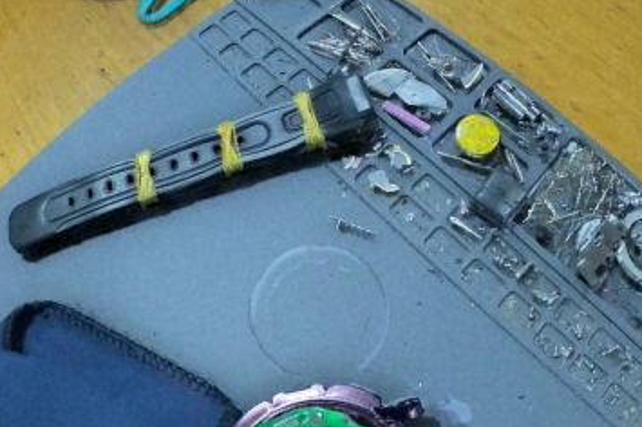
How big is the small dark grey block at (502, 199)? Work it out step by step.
True size ≈ 1.4 cm
Opposite edges: (483, 184), (518, 212)
Apparent size = sqrt((518 - 483)^2 + (212 - 184)^2) = 45 px
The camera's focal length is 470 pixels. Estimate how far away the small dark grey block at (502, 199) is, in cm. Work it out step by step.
Depth = focal length * true size / apparent size = 470 * 1.4 / 45 = 14.6 cm
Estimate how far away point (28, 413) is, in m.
0.108
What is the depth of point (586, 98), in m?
0.164
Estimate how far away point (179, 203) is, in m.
0.147
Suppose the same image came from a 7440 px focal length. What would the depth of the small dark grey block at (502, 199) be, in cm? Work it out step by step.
Depth = focal length * true size / apparent size = 7440 * 1.4 / 45 = 231.5 cm
